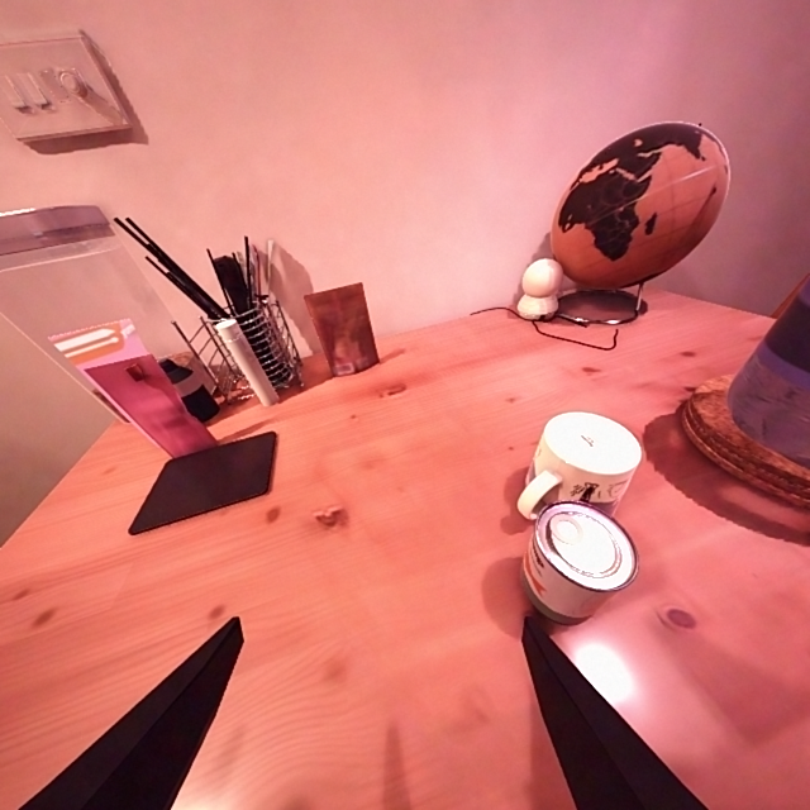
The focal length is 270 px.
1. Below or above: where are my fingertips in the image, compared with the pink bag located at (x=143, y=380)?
Below.
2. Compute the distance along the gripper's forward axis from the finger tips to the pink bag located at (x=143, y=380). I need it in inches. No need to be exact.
10 inches.
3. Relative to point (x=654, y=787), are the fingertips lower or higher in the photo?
Higher.
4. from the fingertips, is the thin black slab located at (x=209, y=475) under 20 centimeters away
No.
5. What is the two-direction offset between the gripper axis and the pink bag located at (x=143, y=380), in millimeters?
Left by 318 millimeters, then up by 37 millimeters.
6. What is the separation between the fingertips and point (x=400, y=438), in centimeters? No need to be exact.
29 centimeters.
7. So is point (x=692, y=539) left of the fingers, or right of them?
Right.
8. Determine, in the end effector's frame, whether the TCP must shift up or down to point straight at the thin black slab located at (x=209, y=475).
Down.
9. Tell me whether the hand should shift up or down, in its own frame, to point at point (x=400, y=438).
Down.
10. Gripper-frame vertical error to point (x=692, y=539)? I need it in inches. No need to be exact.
Down by 3 inches.
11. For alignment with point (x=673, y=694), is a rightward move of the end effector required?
Yes.
